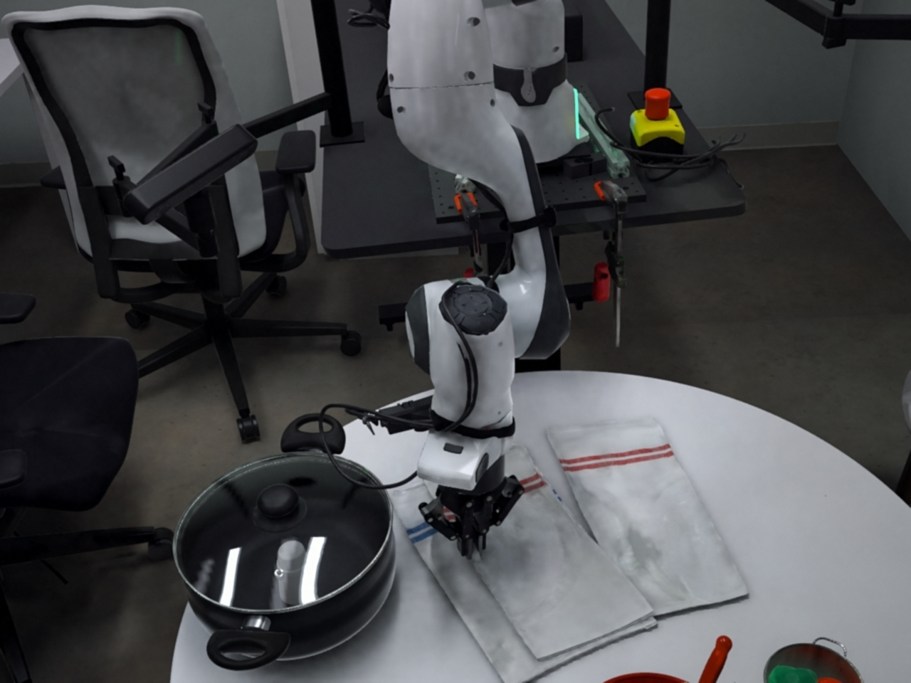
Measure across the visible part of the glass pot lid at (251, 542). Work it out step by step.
Real size ~ 24.4 cm
Opposite edges: (176, 568), (389, 497)
Size in the image = sqrt((389 - 176)**2 + (568 - 497)**2) = 225 px
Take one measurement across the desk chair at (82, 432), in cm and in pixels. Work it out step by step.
Real size ~ 45.3 cm
Opposite edges: (79, 336), (87, 552)
Size in the image = sqrt((87 - 79)**2 + (552 - 336)**2) = 216 px
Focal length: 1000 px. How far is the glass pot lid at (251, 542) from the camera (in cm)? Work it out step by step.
Depth = focal length * real size / size in the image = 1000 * 24.4 / 225 = 108.4 cm
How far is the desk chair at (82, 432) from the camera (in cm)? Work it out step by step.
Depth = focal length * real size / size in the image = 1000 * 45.3 / 216 = 209.7 cm
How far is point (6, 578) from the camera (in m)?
2.15
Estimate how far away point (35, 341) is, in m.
2.07
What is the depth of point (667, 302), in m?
2.88
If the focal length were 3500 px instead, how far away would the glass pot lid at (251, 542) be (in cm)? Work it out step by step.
Depth = focal length * real size / size in the image = 3500 * 24.4 / 225 = 379.6 cm
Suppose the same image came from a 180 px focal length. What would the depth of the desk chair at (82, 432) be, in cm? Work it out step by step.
Depth = focal length * real size / size in the image = 180 * 45.3 / 216 = 37.7 cm
